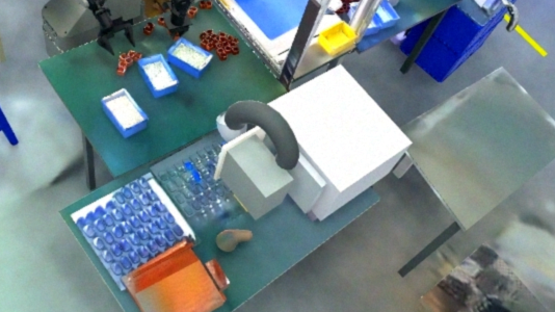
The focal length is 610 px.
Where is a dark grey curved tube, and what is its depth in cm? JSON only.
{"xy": [237, 119], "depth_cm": 205.7}
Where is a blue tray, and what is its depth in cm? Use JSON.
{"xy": [114, 121], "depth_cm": 230.6}
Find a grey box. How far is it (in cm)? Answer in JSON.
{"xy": [259, 195], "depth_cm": 209.6}
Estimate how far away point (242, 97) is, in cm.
254.7
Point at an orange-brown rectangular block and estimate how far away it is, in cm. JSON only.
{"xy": [165, 278], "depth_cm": 206.8}
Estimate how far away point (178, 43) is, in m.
2.54
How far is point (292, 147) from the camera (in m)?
2.03
